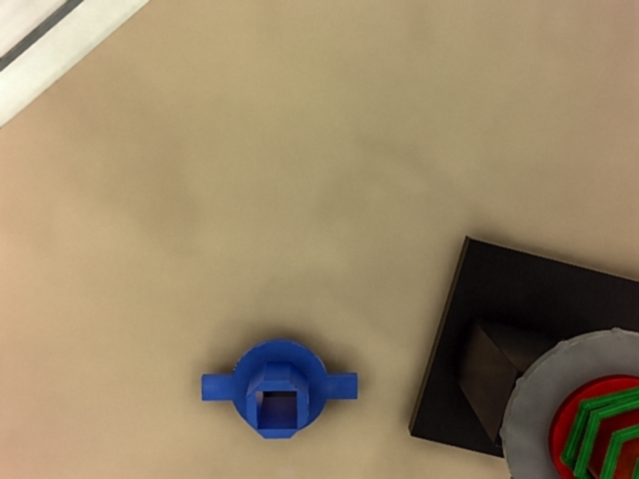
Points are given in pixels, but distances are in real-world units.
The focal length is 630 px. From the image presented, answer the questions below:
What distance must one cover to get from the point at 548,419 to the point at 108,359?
170 millimetres

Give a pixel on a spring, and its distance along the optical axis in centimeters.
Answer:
(621, 405), 17.5 centimeters

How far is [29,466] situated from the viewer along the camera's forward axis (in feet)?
0.871

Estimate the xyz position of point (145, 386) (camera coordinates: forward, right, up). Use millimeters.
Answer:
(260, -72, -61)

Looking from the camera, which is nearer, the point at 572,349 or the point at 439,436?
the point at 572,349

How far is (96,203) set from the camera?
248 millimetres

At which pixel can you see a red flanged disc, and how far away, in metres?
(563, 422), 0.185 metres

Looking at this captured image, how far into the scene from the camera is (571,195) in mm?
249

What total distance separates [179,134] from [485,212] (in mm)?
124

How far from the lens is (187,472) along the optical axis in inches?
10.50

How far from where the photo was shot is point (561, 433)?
18.5cm

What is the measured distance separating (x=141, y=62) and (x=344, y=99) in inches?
3.09

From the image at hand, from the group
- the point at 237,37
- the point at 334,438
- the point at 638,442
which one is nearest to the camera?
the point at 638,442

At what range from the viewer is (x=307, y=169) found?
0.246 m

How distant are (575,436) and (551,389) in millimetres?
14

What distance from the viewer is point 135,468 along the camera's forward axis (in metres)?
0.266

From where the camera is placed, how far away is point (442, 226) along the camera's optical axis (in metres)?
0.250

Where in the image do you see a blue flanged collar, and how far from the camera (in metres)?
[268, 418], 0.241 metres

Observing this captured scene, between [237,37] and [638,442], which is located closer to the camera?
[638,442]

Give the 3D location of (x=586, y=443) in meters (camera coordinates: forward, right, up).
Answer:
(0.175, 0.074, -0.057)
